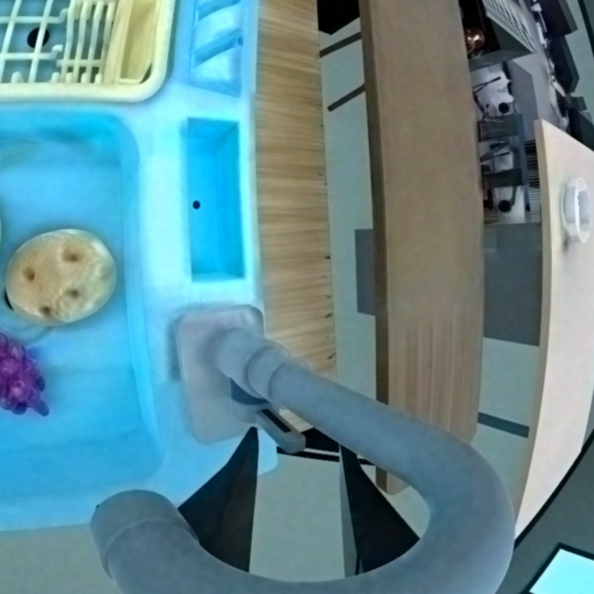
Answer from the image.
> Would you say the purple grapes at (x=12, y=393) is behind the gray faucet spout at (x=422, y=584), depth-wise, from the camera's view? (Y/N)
Y.
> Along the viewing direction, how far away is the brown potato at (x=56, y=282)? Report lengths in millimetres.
179 millimetres.
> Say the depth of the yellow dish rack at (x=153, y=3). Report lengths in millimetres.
156 millimetres.
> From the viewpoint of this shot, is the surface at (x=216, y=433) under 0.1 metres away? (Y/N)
N.
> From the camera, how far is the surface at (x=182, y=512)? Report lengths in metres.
0.110 metres.
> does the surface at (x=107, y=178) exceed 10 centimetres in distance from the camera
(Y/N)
Y.
